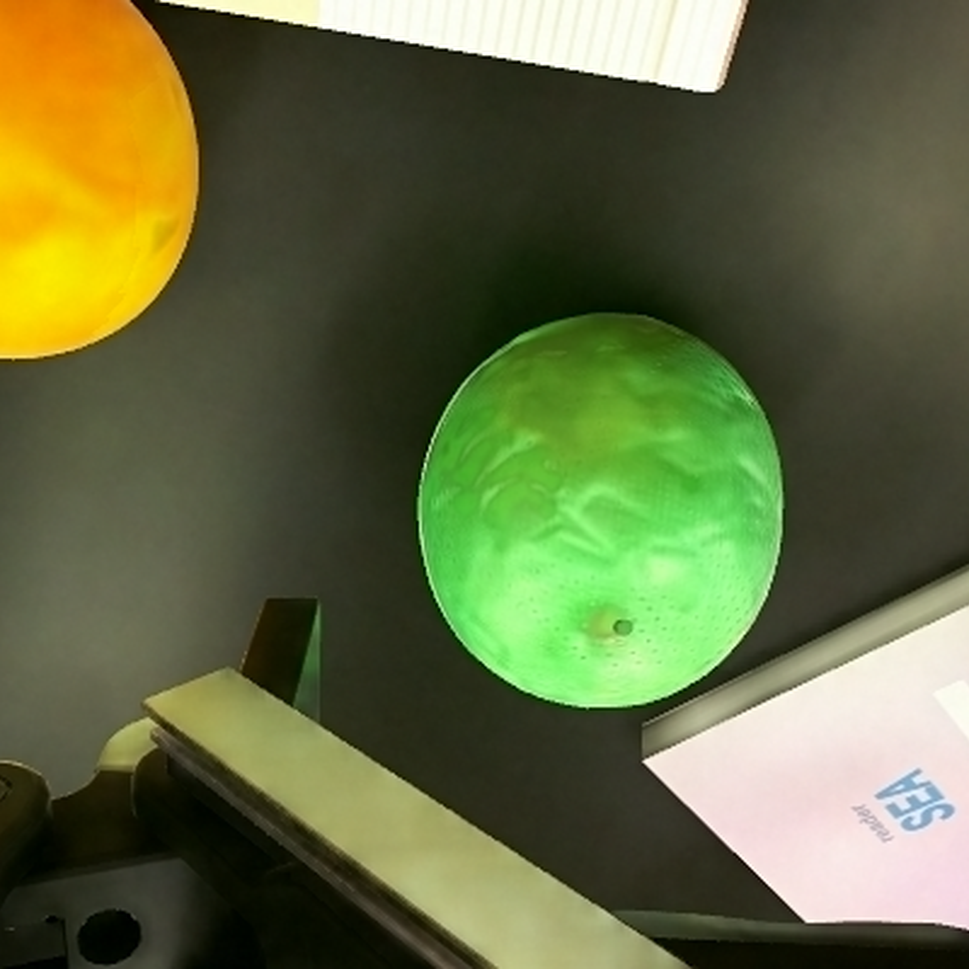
the green fruit near (565, 572) width estimate ... 3 inches.
camera range to the orange near (10, 134) ... 8 inches.
